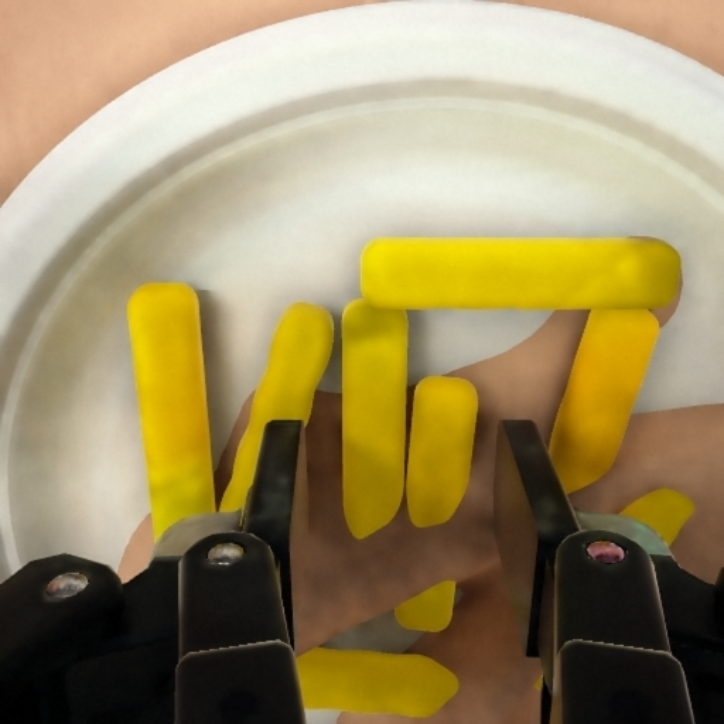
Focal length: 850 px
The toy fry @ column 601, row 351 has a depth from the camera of 14.5cm.
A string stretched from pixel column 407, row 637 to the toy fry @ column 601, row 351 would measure 7.7cm.
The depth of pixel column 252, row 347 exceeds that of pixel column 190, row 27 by 2.0cm.
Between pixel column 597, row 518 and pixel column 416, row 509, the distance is 4.1cm.
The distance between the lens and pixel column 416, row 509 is 15.6cm.
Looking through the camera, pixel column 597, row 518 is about 12.3cm away.
